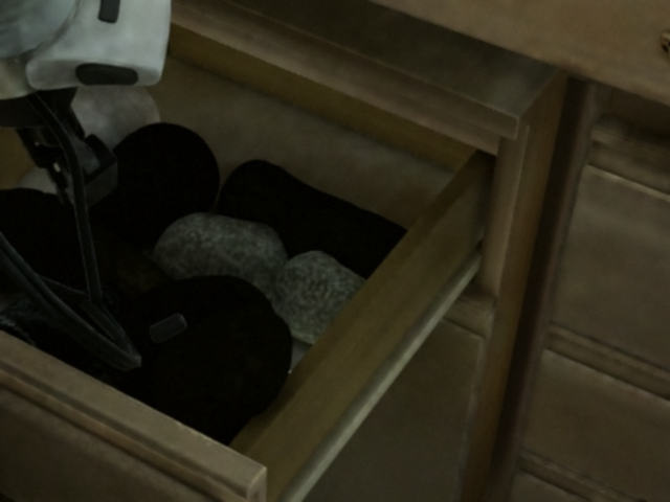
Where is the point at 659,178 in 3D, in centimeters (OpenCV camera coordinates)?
(20.8, -4.7, 92.9)

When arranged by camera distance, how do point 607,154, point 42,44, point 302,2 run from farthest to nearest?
point 302,2, point 607,154, point 42,44

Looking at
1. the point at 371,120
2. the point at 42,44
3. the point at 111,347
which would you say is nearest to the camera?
the point at 111,347

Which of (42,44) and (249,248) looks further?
(249,248)

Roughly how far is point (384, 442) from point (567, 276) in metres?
0.279

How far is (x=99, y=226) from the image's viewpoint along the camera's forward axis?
0.984 meters

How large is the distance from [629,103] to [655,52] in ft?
0.627

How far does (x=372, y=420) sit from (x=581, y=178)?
34.5cm

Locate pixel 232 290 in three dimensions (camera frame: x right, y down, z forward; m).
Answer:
(-0.065, 0.025, 0.921)

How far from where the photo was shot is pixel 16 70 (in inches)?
28.10

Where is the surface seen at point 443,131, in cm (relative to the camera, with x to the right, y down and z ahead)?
(7.5, -8.3, 99.5)

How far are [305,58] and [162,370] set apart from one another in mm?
297

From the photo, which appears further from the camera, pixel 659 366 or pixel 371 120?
pixel 371 120

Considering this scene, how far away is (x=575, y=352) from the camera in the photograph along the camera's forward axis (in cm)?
106.3

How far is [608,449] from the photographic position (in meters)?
1.091

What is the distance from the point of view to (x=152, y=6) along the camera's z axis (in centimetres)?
73.8

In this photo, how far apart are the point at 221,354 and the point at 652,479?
431 mm

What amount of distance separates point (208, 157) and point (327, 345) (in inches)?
8.78

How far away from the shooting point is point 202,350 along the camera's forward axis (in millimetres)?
810

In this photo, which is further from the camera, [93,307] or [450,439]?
[450,439]

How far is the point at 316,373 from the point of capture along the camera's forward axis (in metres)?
0.854

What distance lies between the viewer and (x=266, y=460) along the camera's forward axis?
2.745 ft

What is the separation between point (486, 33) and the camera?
2.533 ft
